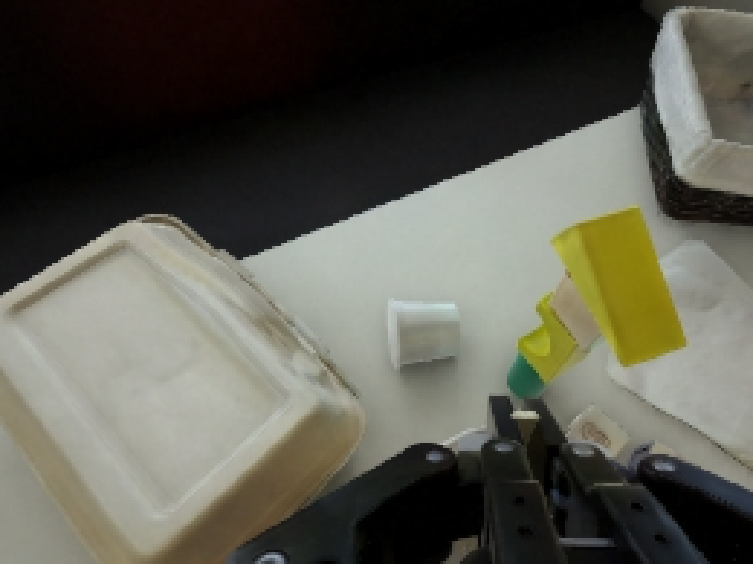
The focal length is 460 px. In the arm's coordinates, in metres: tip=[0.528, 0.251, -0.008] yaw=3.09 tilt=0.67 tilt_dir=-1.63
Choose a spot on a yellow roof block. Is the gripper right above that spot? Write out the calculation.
Yellow roof block: at (618, 293)
Going straight down, the gripper lands at: (487, 456)
Gap right in the picture ≈ 0.042 m
Gap up in the picture ≈ 0.048 m
Picture right, in the arm's axes = (cos(yaw), sin(yaw)) = (cos(3.09), sin(3.09)) = (-0.999, 0.052)
Picture up, in the arm's axes = (-sin(yaw), cos(yaw)) = (-0.052, -0.999)
Move = gap right × picture right + gap up × picture up = 0.042 × (-0.999, 0.052) + 0.048 × (-0.052, -0.999) = (-0.044, -0.046) m
Target = tip + move = (0.528, 0.251) + (-0.044, -0.046) = (0.484, 0.205) m
Length of the move = √((-0.044)² + (-0.046)²) = 0.064 m
Lined up (within 0.02 m)? 0.064 ≥ 0.02, so no
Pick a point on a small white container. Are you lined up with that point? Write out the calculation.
Small white container: at (432, 336)
Going straight down, the gripper lands at: (487, 456)
Gap right in the picture ≈ -0.029 m
Gap up in the picture ≈ 0.083 m
Picture right, in the arm's axes = (cos(yaw), sin(yaw)) = (cos(3.09), sin(3.09)) = (-0.999, 0.052)
Picture up, in the arm's axes = (-sin(yaw), cos(yaw)) = (-0.052, -0.999)
Move = gap right × picture right + gap up × picture up = -0.029 × (-0.999, 0.052) + 0.083 × (-0.052, -0.999) = (0.025, -0.084) m
Target = tip + move = (0.528, 0.251) + (0.025, -0.084) = (0.553, 0.167) m
Length of the move = √(0.025² + (-0.084)²) = 0.088 m
Lined up (within 0.02 m)? 0.088 ≥ 0.02, so no
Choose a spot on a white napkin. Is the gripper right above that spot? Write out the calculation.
White napkin: at (702, 255)
Going straight down, the gripper lands at: (487, 456)
Gap right in the picture ≈ 0.194 m
Gap up in the picture ≈ 0.182 m
Picture right, in the arm's axes = (cos(yaw), sin(yaw)) = (cos(3.09), sin(3.09)) = (-0.999, 0.052)
Picture up, in the arm's axes = (-sin(yaw), cos(yaw)) = (-0.052, -0.999)
Move = gap right × picture right + gap up × picture up = 0.194 × (-0.999, 0.052) + 0.182 × (-0.052, -0.999) = (-0.203, -0.172) m
Target = tip + move = (0.528, 0.251) + (-0.203, -0.172) = (0.325, 0.079) m
Length of the move = √((-0.203)² + (-0.172)²) = 0.266 m
Lined up (within 0.02 m)? 0.266 ≥ 0.02, so no
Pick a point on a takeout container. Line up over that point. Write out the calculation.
Takeout container: at (186, 374)
Going straight down, the gripper lands at: (487, 456)
Gap right in the picture ≈ -0.163 m
Gap up in the picture ≈ 0.038 m
Picture right, in the arm's axes = (cos(yaw), sin(yaw)) = (cos(3.09), sin(3.09)) = (-0.999, 0.052)
Picture up, in the arm's axes = (-sin(yaw), cos(yaw)) = (-0.052, -0.999)
Move = gap right × picture right + gap up × picture up = -0.163 × (-0.999, 0.052) + 0.038 × (-0.052, -0.999) = (0.161, -0.046) m
Target = tip + move = (0.528, 0.251) + (0.161, -0.046) = (0.689, 0.205) m
Length of the move = √(0.161² + (-0.046)²) = 0.167 m
Already lined up (within 0.02 m)? 0.167 ≥ 0.02, so no
